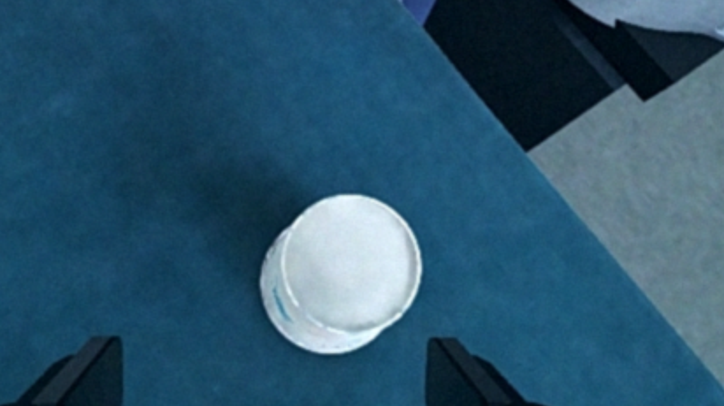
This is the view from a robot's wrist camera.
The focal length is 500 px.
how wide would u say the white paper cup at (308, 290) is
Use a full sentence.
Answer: The span of the white paper cup at (308, 290) from edge to edge is 0.051m.
